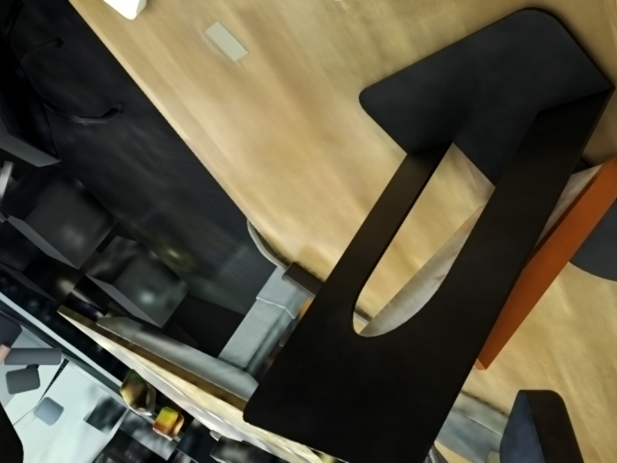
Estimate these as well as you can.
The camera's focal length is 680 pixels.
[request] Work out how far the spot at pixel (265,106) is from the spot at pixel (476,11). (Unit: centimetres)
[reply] 16.4 centimetres
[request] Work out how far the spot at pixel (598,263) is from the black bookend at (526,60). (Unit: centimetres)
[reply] 12.6 centimetres
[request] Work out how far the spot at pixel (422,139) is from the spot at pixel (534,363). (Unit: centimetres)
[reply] 22.3 centimetres
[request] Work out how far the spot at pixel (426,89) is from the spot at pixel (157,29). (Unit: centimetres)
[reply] 17.1 centimetres
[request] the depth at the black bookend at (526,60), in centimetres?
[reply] 24.6 centimetres
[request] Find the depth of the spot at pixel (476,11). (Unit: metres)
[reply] 0.244 metres
